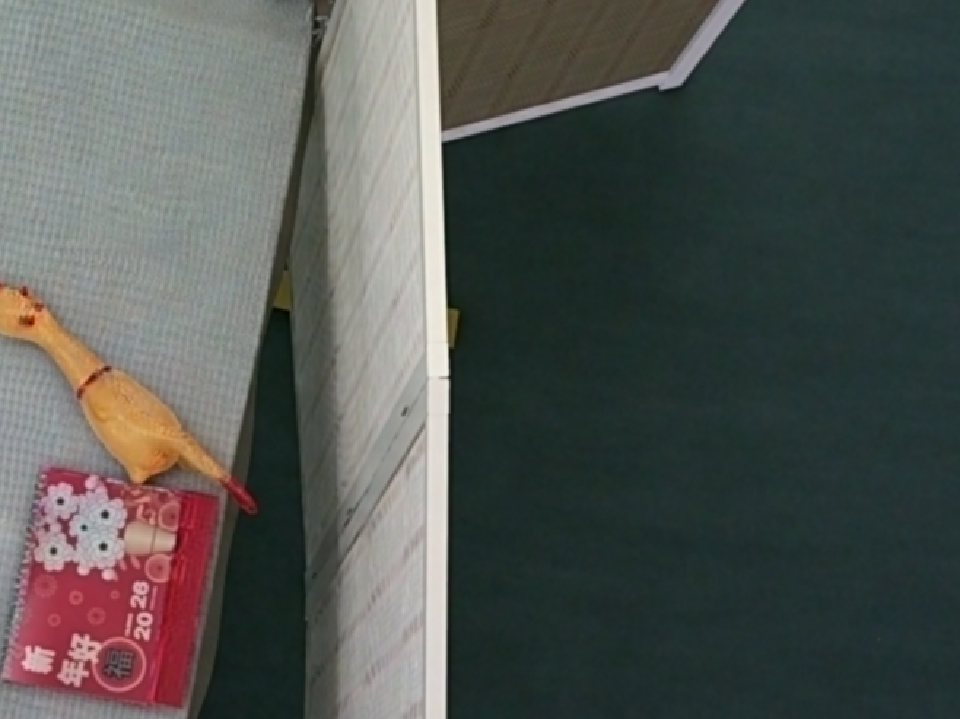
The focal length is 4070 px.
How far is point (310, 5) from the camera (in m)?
4.12
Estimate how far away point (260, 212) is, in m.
4.08
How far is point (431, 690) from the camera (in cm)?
296.2
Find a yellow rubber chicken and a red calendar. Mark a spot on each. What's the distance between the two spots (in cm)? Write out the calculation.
Yellow rubber chicken: pixel (111, 413), depth ≈ 395.5 cm
Red calendar: pixel (97, 575), depth ≈ 397.3 cm
Gap in the image plane ≈ 16.1 cm
Depth gap = 397.3 - 395.5 = 1.8 cm
Total distance = √(gap in the image plane² + depth gap²) = √(16.1² + 1.8²) = 16.2 cm
